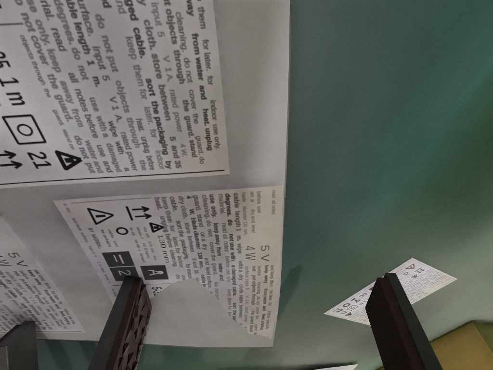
Prompt: i need the depth for the surface at (432, 145)
Answer in mm.
Response: 145 mm.

Prompt: Where's the surface at (478, 137) relative to the claw, left or right?
Response: Right.

Prompt: Say whether the arm needs to shift left or right to align with the surface at (434, 258).
Response: Right.

Prompt: How far left/right must the TCP travel to sit in line with the surface at (432, 145)? Answer in mm.
Response: 79 mm right.

Prompt: how far ahead of the gripper tips is the surface at (434, 258) along its axis
Answer in mm.
Response: 72 mm.

